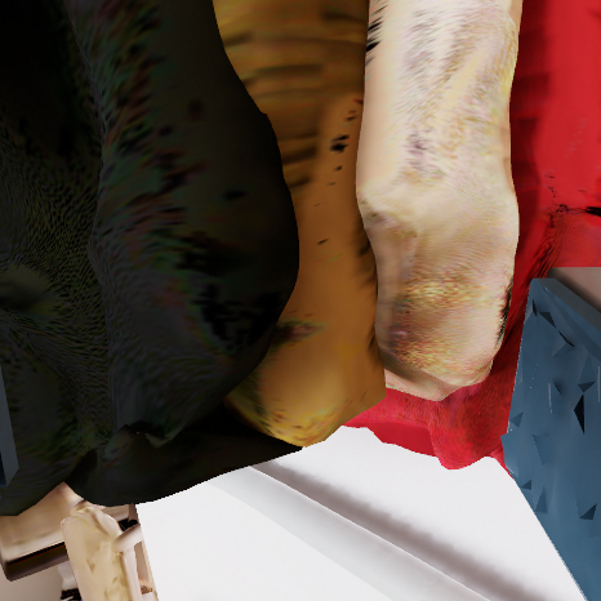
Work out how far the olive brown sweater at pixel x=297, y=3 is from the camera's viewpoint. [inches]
6.5 in, roughly.
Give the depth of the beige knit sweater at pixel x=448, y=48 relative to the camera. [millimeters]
The camera is 181 mm from the beige knit sweater at pixel x=448, y=48.
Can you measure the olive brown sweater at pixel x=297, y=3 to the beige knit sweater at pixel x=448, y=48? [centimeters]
About 4.2 cm apart.
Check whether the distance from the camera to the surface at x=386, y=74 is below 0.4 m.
Yes
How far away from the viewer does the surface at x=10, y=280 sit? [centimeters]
It's roughly 30.0 cm from the lens.
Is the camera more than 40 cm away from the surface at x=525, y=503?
No
